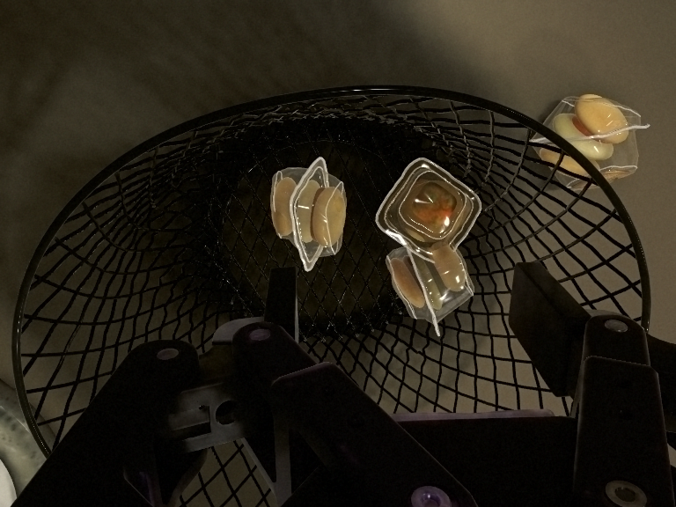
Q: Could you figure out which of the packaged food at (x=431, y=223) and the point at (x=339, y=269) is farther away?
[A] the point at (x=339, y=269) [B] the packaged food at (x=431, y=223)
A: [A] the point at (x=339, y=269)
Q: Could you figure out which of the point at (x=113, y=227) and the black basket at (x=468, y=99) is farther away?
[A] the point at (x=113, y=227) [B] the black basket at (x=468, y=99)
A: [A] the point at (x=113, y=227)
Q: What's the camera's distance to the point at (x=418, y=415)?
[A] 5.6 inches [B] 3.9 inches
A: [B] 3.9 inches
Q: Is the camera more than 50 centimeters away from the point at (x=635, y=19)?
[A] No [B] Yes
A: [A] No
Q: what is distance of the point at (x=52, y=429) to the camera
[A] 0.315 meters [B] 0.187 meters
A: [A] 0.315 meters
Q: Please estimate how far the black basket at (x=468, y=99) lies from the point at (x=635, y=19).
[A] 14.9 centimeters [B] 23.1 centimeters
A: [A] 14.9 centimeters
